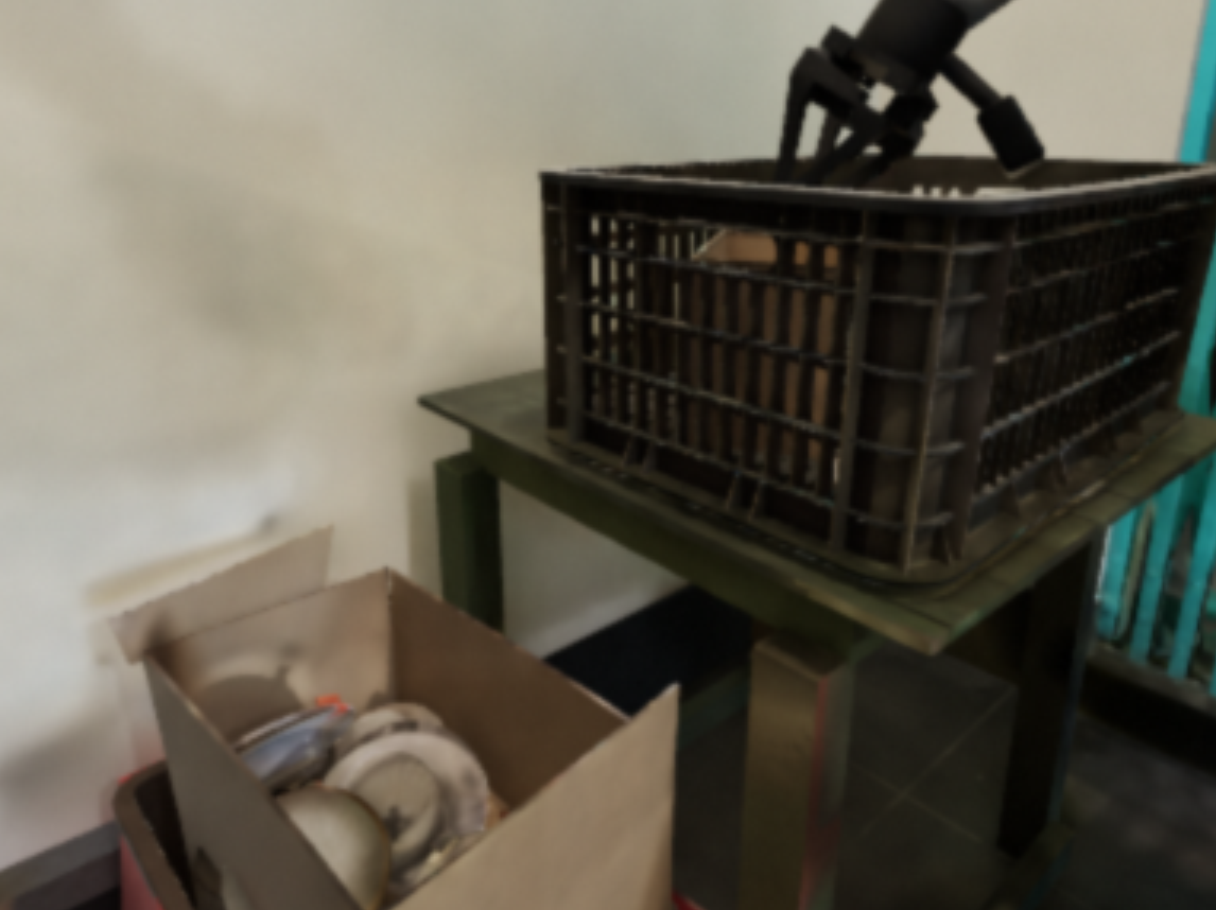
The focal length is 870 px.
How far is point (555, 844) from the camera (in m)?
0.455
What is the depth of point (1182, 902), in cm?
88.2
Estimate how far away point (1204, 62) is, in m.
0.970
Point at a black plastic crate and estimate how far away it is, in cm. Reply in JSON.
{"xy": [985, 307], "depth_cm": 44.2}
